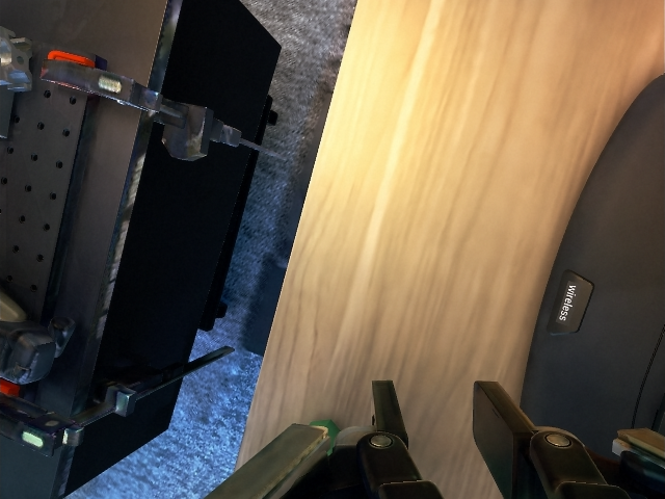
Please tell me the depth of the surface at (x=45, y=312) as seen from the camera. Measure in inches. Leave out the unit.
15.2

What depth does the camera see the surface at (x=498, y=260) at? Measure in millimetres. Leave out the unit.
313

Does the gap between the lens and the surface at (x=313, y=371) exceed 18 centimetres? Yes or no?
yes

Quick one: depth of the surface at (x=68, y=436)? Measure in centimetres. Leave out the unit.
35.9

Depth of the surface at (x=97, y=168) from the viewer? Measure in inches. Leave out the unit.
15.1

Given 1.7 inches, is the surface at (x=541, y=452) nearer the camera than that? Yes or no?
no

